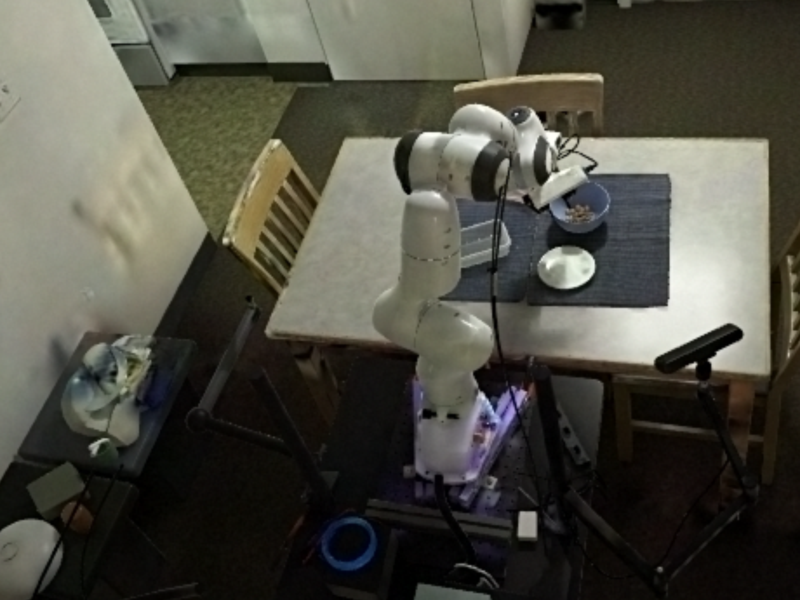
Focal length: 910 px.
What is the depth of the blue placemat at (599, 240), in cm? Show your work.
Physical size ~ 33.1 cm
Endpoints: (534, 240), (669, 240)
Apparent size = 669 - 534 = 135 px
Depth = focal length * physical size / apparent size = 910 * 33.1 / 135 = 223.1 cm
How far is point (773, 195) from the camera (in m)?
3.227
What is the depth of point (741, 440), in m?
2.187
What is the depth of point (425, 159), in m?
1.615
